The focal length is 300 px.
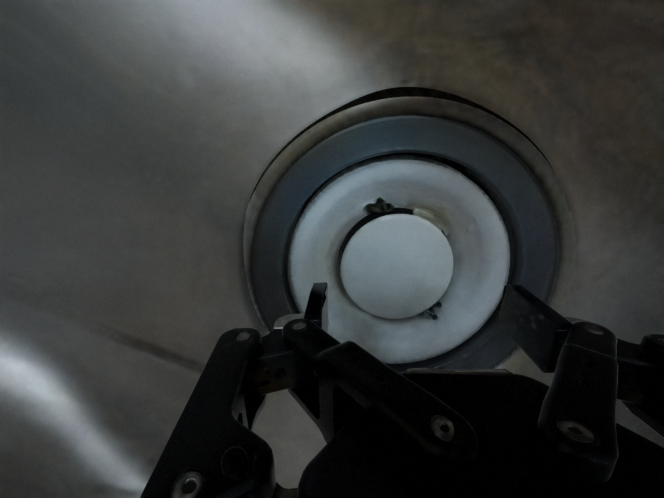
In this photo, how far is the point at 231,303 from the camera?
19.1 cm

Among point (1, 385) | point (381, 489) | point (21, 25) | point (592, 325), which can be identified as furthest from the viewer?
point (1, 385)

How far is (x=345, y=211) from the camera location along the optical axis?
19.4 cm

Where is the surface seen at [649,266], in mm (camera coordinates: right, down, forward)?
(184, 10, 173)

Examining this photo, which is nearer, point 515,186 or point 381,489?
point 381,489

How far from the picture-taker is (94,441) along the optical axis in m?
0.198

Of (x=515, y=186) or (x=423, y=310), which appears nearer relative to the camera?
(x=515, y=186)

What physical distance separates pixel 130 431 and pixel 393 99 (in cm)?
26.9

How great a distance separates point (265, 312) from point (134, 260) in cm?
8.5

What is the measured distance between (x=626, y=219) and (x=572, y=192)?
3.5cm

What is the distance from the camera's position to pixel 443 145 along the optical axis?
6.41 inches

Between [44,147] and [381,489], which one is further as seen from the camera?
[44,147]

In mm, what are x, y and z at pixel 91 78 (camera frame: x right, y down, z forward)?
(-121, -86, 150)

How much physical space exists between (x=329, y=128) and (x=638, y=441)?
0.159 m

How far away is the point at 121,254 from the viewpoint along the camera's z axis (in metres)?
0.181

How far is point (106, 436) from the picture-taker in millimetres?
201

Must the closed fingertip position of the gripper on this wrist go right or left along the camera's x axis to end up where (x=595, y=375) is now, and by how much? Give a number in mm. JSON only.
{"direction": "right", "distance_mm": 25}

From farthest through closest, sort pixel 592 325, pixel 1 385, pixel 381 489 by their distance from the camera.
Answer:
pixel 1 385, pixel 592 325, pixel 381 489

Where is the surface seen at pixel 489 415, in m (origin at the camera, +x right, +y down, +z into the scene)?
(0.038, 0.040, 0.072)

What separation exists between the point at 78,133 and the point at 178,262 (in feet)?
0.276

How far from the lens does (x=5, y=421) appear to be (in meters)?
0.175

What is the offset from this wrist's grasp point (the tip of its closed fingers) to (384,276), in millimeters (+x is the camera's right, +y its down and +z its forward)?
(-6, -4, 37)

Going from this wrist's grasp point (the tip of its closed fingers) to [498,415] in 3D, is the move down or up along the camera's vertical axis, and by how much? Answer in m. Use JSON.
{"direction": "down", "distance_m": 0.018}

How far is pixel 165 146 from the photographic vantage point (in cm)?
15.8

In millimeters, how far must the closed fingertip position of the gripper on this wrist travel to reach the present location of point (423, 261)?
40

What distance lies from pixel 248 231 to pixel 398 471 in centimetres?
14.7

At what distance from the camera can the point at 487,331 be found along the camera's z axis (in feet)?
0.655
